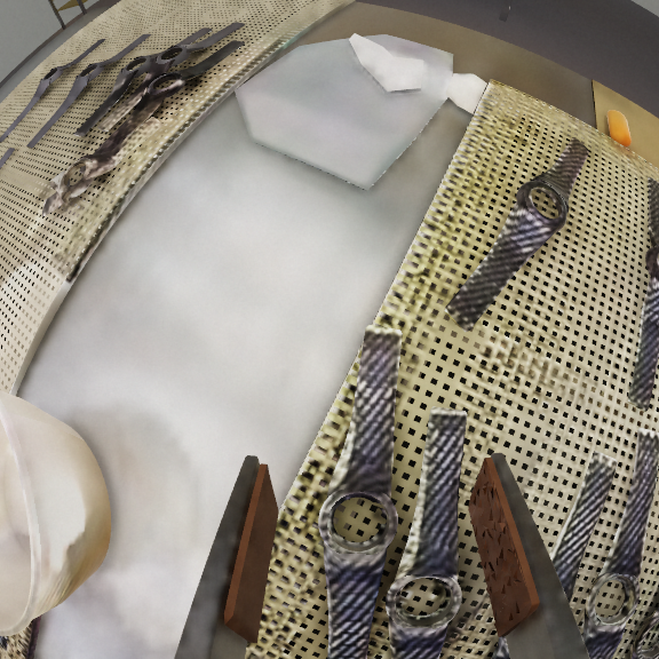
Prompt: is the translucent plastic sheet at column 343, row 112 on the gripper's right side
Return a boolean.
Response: False

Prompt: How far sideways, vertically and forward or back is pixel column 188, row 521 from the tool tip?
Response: Left: 3.9 inches; down: 3.2 inches; forward: 1.3 inches.

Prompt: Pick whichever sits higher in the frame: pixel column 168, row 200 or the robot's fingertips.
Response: Pixel column 168, row 200.

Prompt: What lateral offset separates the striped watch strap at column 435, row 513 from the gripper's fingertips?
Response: Right: 1.3 inches.

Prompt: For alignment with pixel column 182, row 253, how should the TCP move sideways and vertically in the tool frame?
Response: Left: 4.8 inches; up: 1.4 inches.

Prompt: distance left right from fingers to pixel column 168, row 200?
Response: Left: 5.7 inches.

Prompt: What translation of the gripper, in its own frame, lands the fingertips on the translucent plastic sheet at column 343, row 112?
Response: Left: 0.6 inches; up: 5.0 inches; forward: 9.3 inches.

